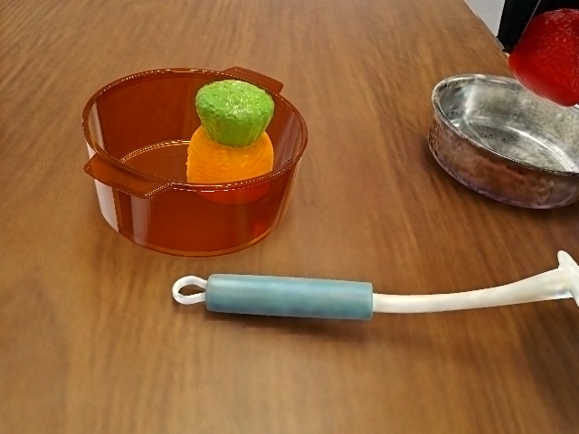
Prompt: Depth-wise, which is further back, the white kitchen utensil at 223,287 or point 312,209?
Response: Point 312,209.

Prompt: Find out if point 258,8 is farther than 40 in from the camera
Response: Nope.

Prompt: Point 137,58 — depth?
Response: 12.6 in.

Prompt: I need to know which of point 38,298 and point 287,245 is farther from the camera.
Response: Point 287,245.

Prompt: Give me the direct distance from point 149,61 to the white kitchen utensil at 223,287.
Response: 7.5 in.

